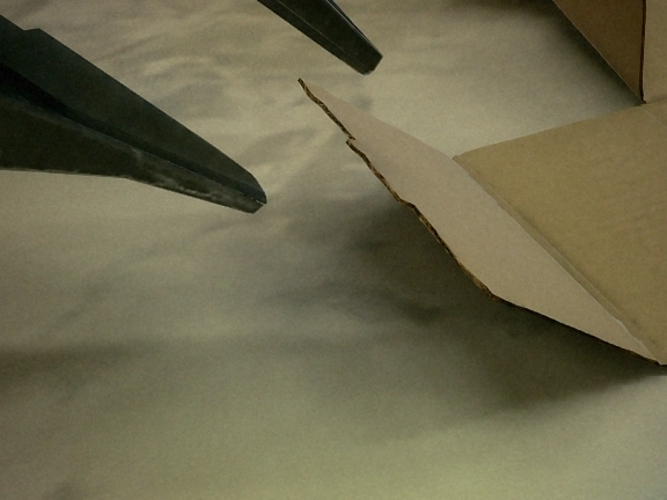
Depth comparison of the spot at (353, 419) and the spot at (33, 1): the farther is the spot at (33, 1).
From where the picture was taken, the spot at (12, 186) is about 39.4 cm away.
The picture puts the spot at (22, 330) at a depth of 34.5 cm.
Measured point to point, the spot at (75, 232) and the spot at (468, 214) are 10.3 cm apart.
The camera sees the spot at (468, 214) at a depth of 34.5 cm.
